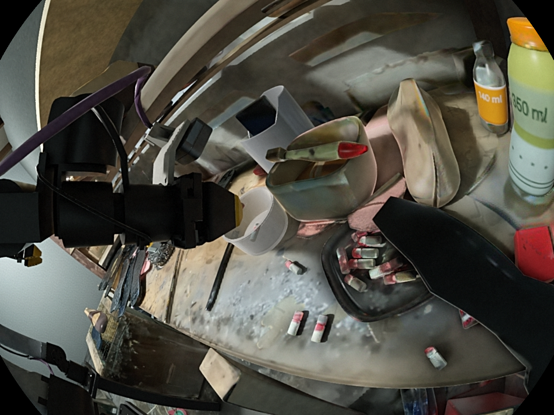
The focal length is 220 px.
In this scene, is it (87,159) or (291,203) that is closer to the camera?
(87,159)

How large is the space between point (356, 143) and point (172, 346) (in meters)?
0.95

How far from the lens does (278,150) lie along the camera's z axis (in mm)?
248

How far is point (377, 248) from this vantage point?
168mm

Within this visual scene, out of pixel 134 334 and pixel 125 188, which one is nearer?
pixel 125 188

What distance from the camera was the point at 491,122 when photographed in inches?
6.10

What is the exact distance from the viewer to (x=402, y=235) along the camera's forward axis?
0.504 feet

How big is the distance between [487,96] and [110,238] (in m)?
0.41

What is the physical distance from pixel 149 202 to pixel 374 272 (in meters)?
0.19

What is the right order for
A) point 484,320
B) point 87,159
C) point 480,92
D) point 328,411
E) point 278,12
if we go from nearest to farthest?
point 484,320
point 87,159
point 480,92
point 278,12
point 328,411

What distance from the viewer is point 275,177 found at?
0.878 ft

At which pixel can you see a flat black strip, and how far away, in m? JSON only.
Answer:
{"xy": [489, 276], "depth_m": 0.091}

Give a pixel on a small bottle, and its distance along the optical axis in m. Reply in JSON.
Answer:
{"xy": [497, 122], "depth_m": 0.146}

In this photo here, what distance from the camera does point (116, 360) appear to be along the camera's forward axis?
468mm

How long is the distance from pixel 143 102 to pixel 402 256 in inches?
12.55

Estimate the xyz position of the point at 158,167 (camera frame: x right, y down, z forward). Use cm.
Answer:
(-12.1, -4.1, 19.6)

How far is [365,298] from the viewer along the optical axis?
154 mm

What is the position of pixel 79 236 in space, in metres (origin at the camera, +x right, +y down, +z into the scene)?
(-0.152, 0.022, 0.116)

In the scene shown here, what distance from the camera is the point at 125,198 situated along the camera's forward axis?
0.15 meters

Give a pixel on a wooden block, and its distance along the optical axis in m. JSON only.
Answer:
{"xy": [236, 386], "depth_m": 0.175}
